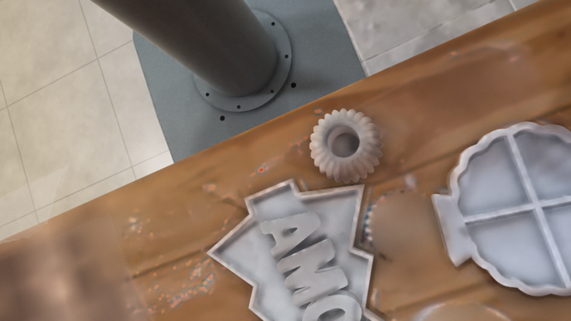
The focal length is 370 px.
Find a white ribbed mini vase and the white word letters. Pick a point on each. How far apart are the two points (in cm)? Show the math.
White ribbed mini vase: pixel (340, 151), depth ≈ 28.0 cm
White word letters: pixel (310, 259), depth ≈ 27.0 cm
Difference in the image plane ≈ 8.3 cm
Depth difference = 28.0 - 27.0 = 1.0 cm
Straight-line distance = sqrt(difference in the image plane^2 + depth difference^2) = sqrt(8.3^2 + 1.0^2) = 8.4 cm
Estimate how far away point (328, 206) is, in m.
0.283
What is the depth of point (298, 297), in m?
0.270
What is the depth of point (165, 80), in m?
0.917
